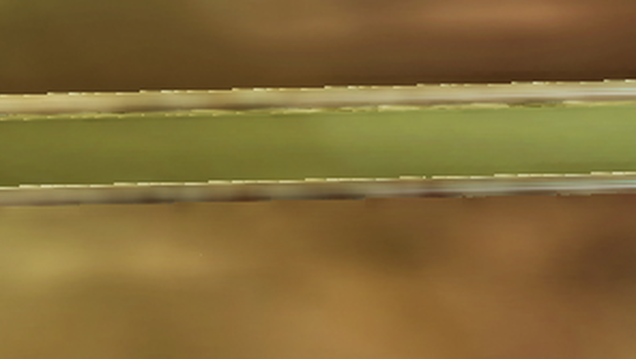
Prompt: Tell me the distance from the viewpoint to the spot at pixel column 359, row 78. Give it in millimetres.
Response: 246

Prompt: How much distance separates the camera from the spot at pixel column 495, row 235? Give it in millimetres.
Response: 227

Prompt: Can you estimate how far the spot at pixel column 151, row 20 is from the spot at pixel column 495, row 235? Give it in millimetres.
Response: 68

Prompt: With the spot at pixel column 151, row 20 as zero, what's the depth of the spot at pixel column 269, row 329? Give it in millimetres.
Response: -38

